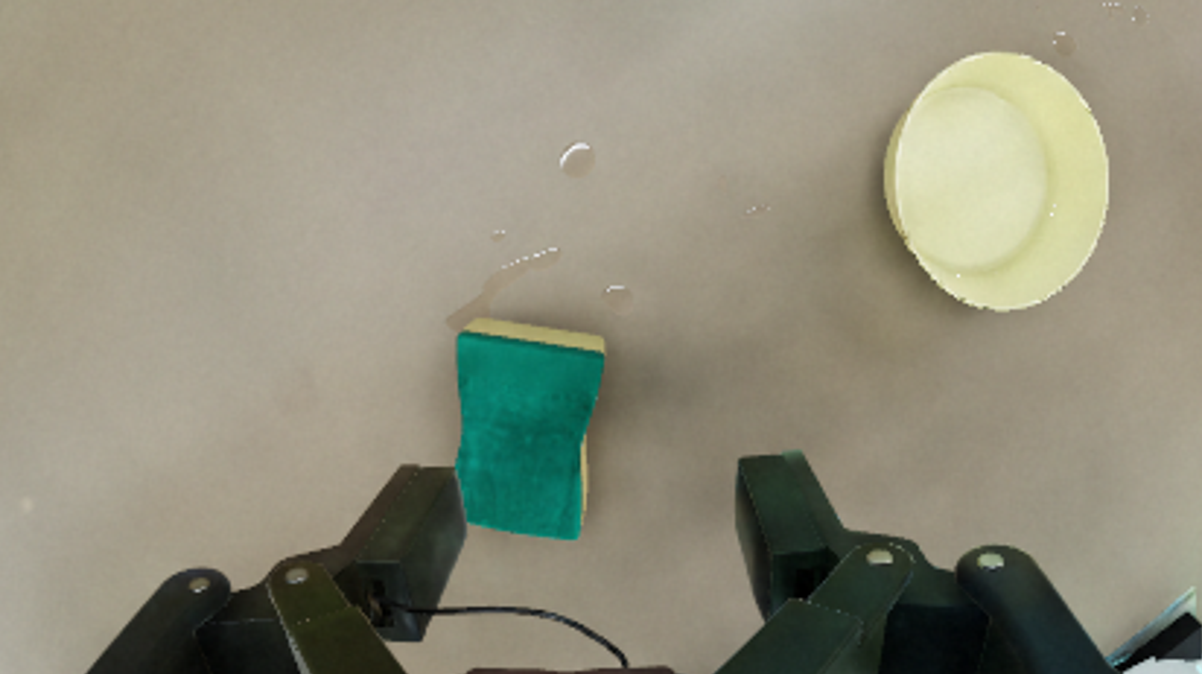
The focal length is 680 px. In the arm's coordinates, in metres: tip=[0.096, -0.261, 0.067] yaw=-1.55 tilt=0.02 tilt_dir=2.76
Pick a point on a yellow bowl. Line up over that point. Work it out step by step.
Yellow bowl: pixel (999, 217)
Spot straight below the gripper: (618, 333)
Error right in the image: about 0.197 m
Error up in the image: about 0.050 m
Image right, in the arm's axes = (cos(yaw), sin(yaw)) = (cos(-1.55), sin(-1.55)) = (0.021, -1.000)
Image up, in the arm's axes = (-sin(yaw), cos(yaw)) = (1.000, 0.021)
Move = error right * image right + error up * image up = 0.197 * (0.021, -1.000) + 0.050 * (1.000, 0.021) = (0.054, -0.196) m
Goal = tip + move = (0.096, -0.261) + (0.054, -0.196) = (0.150, -0.457) m
Distance to move = sqrt(0.054^2 + (-0.196)^2) = 0.203 m
Lined up before the move (within 0.02 m)? 0.203 >= 0.02, so no
